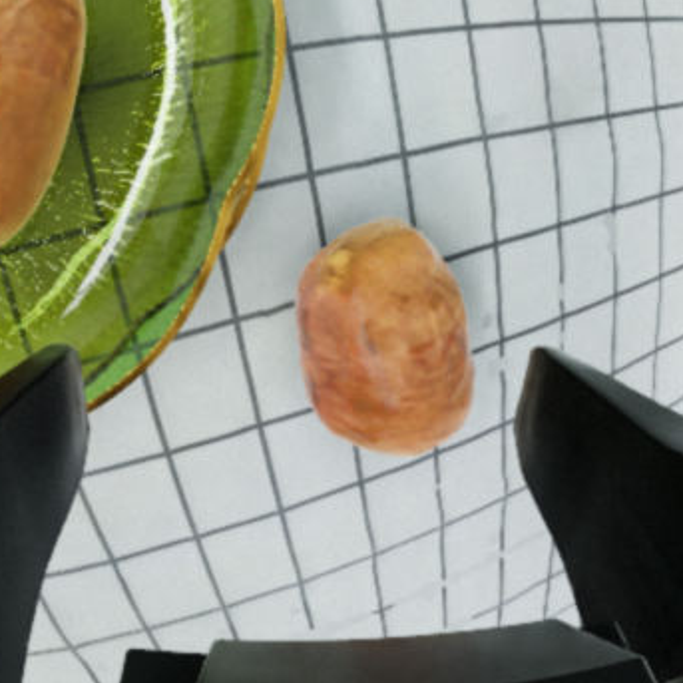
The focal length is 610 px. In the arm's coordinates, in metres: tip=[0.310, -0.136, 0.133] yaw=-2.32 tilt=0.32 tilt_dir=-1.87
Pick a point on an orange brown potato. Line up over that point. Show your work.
Orange brown potato: at (361, 359)
Spot straight below the gripper: (206, 259)
Gap right in the picture ≈ 0.039 m
Gap up in the picture ≈ -0.023 m
Picture right, in the arm's axes = (cos(yaw), sin(yaw)) = (cos(-2.32), sin(-2.32)) = (-0.681, -0.732)
Picture up, in the arm's axes = (-sin(yaw), cos(yaw)) = (0.732, -0.681)
Move = gap right * picture right + gap up * picture up = 0.039 * (-0.681, -0.732) + (-0.023) * (0.732, -0.681) = (-0.043, -0.013) m
Target = tip + move = (0.310, -0.136) + (-0.043, -0.013) = (0.267, -0.149) m
Length of the move = sqrt((-0.043)^2 + (-0.013)^2) = 0.045 m
Lined up already (within 0.02 m)? 0.045 >= 0.02, so no
